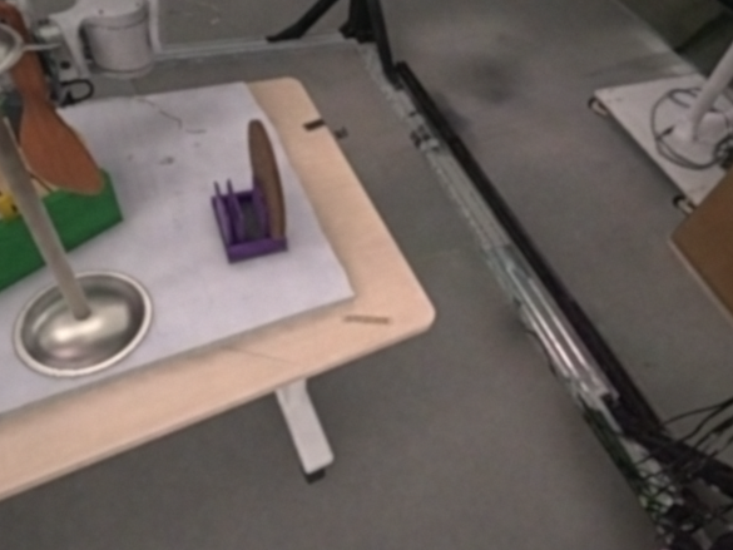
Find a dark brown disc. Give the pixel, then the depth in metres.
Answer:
(258, 137), 0.760 metres

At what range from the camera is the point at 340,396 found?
56.42 inches

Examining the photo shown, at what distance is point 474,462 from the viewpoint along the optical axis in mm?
1368

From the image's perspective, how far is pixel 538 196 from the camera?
190.0 cm

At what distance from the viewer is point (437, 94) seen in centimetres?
216.7

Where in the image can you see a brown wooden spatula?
(43, 140)

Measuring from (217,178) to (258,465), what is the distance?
0.688 meters

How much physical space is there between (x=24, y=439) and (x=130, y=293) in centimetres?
18.9

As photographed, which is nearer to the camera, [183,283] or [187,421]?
[187,421]

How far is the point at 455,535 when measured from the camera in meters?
1.278

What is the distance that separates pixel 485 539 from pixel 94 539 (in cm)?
77.4

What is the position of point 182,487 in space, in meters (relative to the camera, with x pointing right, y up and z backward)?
(-0.367, -0.428, -1.295)

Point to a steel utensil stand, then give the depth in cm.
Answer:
(58, 333), 74.4 cm

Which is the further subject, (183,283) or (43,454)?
(183,283)

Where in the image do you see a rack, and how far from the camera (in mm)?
(241, 237), 832 mm

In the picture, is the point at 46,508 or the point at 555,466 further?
the point at 555,466

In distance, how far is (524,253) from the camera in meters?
1.718

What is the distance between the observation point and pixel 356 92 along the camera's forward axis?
211.7cm

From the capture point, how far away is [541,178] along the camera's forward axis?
1.953m

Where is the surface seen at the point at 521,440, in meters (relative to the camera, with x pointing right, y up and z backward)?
(0.385, -0.397, -1.407)

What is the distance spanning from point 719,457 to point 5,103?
5.389 ft
